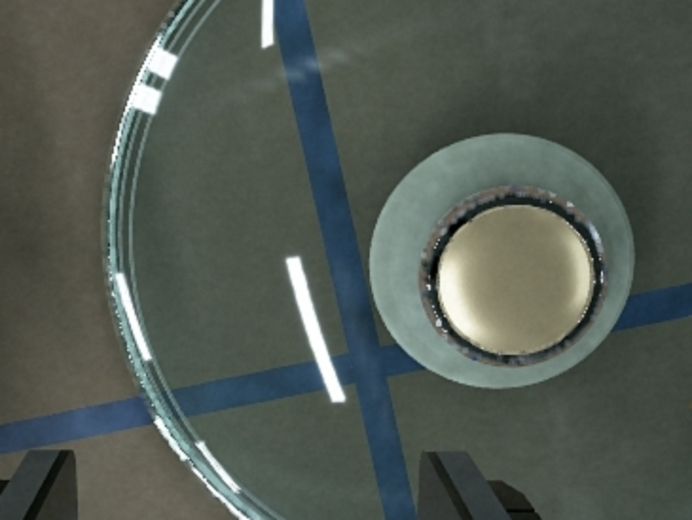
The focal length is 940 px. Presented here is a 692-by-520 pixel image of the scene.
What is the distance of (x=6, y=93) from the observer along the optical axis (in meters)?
0.290

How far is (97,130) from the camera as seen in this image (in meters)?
0.292

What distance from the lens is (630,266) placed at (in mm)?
266

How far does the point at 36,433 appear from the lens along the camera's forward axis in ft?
1.017

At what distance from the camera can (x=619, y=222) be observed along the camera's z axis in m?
0.264

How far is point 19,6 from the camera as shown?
0.285m

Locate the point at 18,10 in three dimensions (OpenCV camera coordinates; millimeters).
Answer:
(-103, -78, 285)

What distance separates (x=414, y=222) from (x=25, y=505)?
157mm

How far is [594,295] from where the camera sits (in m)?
0.244

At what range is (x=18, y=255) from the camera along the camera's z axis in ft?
0.982

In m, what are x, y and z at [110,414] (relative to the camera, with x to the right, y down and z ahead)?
(-0.079, 0.052, 0.309)

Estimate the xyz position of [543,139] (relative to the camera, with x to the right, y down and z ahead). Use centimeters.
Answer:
(5.3, -3.2, 26.0)

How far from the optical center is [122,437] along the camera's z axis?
0.311 metres
